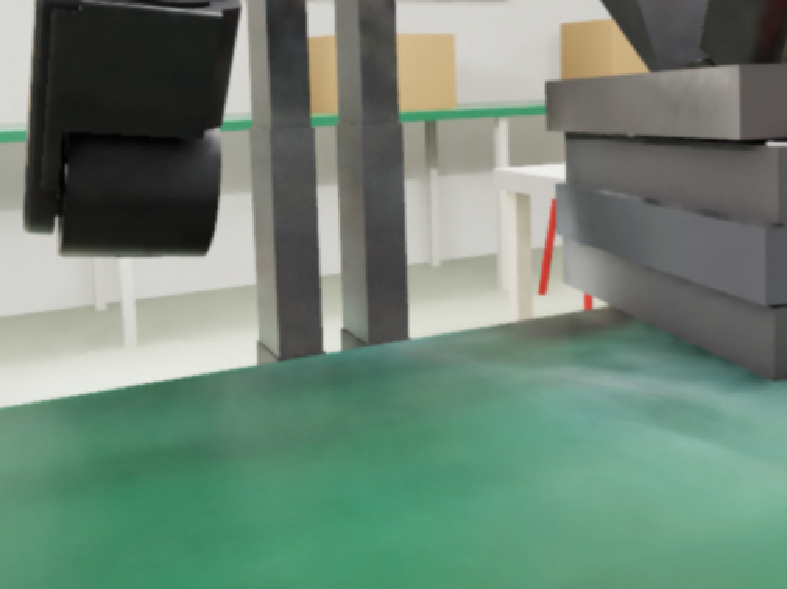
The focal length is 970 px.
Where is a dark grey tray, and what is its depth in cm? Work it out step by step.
Position in the image: (759, 105)
Opposite edges: (735, 65), (737, 140)
Size in the image = sqrt((737 - 735)^2 + (140 - 65)^2) = 75 px
Physical size: about 3.2 cm
Depth = focal length * physical size / size in the image = 970 * 3.2 / 75 = 41.4 cm
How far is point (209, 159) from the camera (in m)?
0.567
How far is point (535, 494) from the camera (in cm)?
31.4
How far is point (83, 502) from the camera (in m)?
0.318
